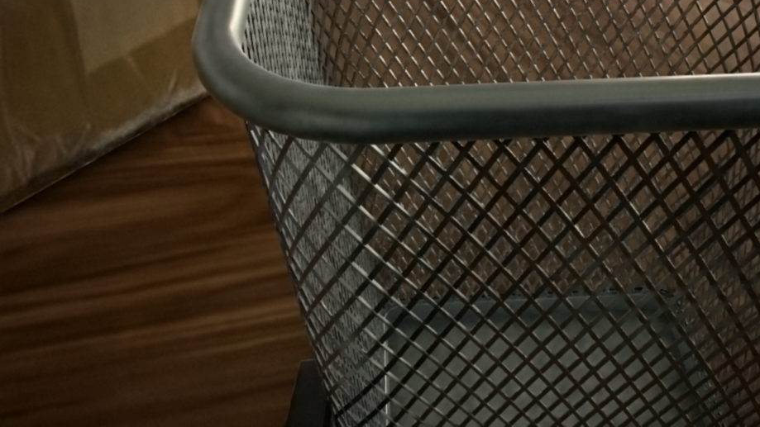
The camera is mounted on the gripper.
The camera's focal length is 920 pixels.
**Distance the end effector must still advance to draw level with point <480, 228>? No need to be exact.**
Around 4 centimetres.

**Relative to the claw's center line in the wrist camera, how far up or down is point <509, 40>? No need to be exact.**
Up 4 centimetres.

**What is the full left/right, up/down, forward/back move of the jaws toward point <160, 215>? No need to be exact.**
Left 10 centimetres / up 1 centimetre / forward 9 centimetres.

